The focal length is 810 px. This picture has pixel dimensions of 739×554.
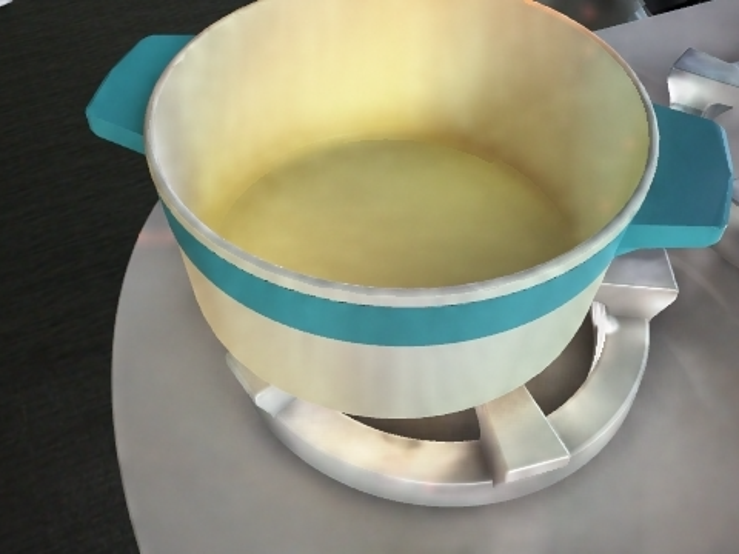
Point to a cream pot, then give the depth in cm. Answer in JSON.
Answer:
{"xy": [293, 151], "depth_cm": 27.2}

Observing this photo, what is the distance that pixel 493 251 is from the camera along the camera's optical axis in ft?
0.814

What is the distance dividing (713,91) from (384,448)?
0.196m

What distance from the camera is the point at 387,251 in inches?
9.75

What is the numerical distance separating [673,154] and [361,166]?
0.108 meters

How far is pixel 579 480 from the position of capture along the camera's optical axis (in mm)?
230

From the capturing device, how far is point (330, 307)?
0.544 feet

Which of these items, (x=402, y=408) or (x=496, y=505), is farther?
(x=496, y=505)

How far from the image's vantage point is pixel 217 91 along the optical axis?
23.4 cm

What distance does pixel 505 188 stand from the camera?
26.7cm

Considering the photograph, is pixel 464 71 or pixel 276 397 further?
pixel 464 71

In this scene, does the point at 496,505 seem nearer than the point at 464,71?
Yes

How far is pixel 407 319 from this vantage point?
0.166 meters

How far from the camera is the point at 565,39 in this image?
0.229 m

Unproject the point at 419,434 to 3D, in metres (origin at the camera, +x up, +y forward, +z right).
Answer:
(-0.046, 0.238, 0.015)

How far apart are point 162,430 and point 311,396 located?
6.2cm

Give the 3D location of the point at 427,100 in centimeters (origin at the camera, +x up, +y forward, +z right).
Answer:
(5.9, 26.9, 1.9)

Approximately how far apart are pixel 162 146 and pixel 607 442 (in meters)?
0.150
